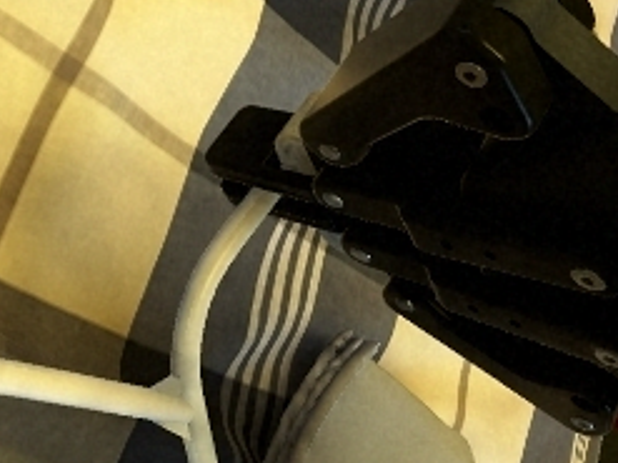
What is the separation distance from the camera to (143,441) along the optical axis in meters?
0.337

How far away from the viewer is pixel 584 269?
161mm

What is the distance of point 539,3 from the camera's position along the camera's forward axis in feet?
0.463

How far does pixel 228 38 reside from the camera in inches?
14.31

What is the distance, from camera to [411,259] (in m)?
0.201

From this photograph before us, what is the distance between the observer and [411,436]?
48.2 cm

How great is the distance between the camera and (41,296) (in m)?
0.312

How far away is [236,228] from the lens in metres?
0.213

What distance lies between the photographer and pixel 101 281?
0.334m
